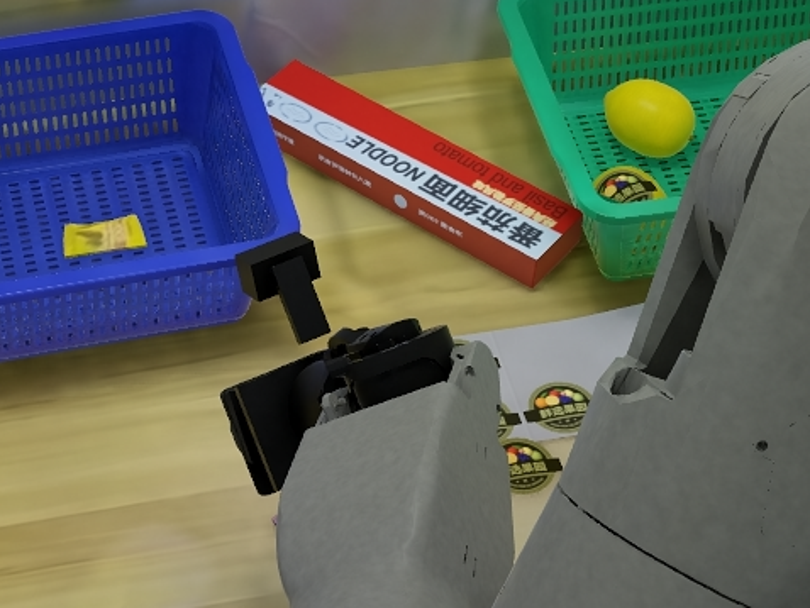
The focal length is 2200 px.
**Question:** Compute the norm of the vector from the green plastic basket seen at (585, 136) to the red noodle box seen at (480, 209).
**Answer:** about 0.15 meters

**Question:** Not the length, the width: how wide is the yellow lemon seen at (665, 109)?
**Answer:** about 0.07 meters

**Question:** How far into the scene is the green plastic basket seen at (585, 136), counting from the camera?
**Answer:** about 1.75 meters

